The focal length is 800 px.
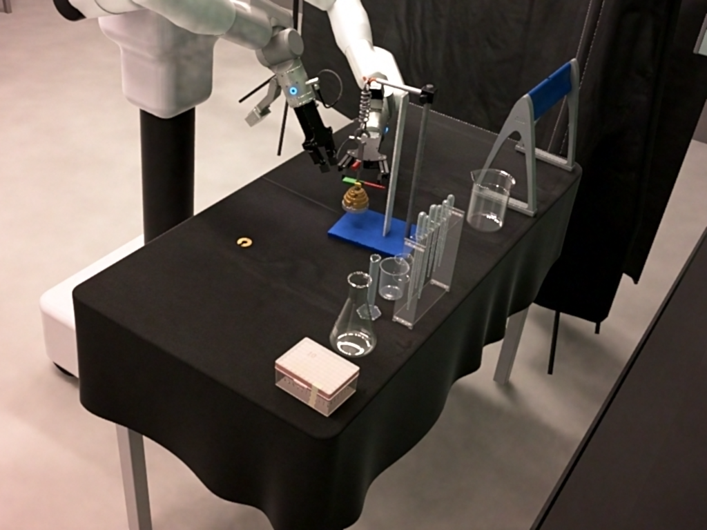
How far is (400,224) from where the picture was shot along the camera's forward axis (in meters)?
1.743

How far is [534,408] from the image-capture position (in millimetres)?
2400

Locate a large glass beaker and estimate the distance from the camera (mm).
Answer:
[494, 192], 1702 mm

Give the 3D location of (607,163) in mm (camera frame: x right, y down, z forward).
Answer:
(683, -273, 2157)

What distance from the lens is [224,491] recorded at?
145.5cm

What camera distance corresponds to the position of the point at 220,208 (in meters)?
1.759

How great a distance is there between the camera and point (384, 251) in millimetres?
1656

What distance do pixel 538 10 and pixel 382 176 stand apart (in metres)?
1.141

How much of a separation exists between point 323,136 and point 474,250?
1.314 ft

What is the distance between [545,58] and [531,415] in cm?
113.0

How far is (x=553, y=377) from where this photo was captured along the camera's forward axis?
2.517m

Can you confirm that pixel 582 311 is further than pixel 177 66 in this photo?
Yes

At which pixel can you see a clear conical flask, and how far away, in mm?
(346, 330), 1380 mm

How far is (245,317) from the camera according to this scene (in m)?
1.470

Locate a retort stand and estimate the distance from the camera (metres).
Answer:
(391, 230), 1.722 metres

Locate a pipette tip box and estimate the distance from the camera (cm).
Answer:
(306, 365), 130.7 cm

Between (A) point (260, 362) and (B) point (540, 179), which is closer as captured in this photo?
(A) point (260, 362)

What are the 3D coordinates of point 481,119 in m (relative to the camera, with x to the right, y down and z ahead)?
(0.458, -0.520, 2.872)

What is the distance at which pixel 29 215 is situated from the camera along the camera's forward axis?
2.979 meters

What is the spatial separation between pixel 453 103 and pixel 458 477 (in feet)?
4.620

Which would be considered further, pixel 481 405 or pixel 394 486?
pixel 481 405
